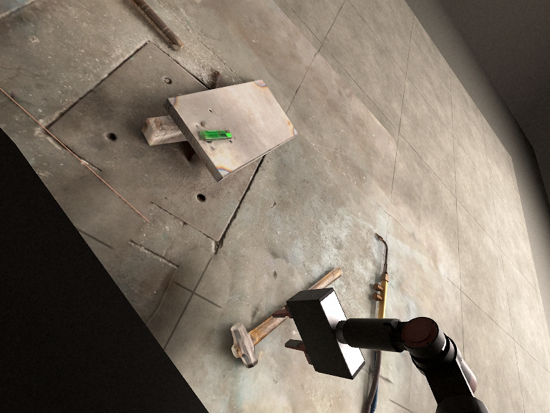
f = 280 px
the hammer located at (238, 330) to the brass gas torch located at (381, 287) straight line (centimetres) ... 54.5
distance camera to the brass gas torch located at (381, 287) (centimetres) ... 91.5
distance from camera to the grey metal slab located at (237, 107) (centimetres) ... 73.1
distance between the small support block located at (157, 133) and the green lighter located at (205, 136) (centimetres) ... 9.8
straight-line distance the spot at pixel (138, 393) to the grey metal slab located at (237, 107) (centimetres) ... 65.6
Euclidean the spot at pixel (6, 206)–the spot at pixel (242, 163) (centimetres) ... 49.1
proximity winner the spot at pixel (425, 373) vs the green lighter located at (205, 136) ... spot at pixel (425, 373)
